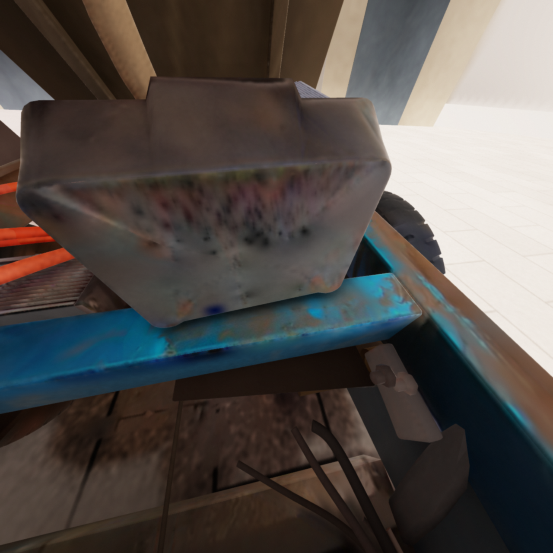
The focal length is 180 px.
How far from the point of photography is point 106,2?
22.9cm

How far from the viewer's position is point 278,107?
7.5cm

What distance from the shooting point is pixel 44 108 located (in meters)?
0.07

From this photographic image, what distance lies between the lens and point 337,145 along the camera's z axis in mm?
76

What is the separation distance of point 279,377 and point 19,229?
310mm

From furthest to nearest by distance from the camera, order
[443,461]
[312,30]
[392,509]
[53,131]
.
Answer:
[312,30] → [392,509] → [443,461] → [53,131]

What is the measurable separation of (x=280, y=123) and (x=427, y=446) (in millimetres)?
276

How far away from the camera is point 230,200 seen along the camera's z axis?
0.240ft

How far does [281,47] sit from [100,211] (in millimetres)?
825

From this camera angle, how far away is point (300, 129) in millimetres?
74

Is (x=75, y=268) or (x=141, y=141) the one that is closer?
(x=141, y=141)

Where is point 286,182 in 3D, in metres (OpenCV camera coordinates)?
(0.004, -0.039, 0.074)

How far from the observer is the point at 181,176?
6.3cm

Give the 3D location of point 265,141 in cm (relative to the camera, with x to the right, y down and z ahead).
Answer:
(-0.5, -5.3, 7.0)

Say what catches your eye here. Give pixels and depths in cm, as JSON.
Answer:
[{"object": "grey box", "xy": [146, 179], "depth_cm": 6.1}]

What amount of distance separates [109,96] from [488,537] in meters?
1.19

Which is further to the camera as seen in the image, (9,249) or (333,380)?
(9,249)

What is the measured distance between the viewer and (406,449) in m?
0.19
